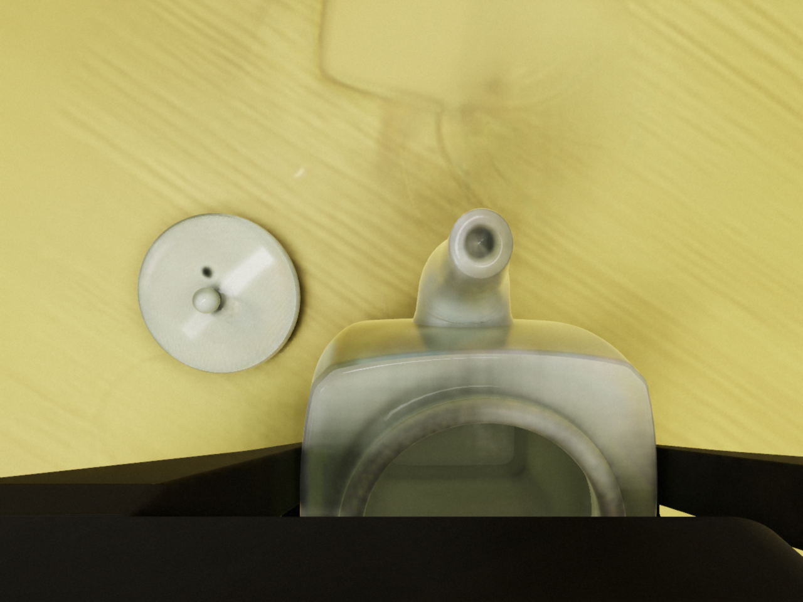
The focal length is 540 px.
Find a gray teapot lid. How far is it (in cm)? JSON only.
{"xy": [242, 287], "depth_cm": 17.8}
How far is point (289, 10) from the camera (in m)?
0.181
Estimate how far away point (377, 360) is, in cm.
9.0
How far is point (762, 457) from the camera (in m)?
0.074
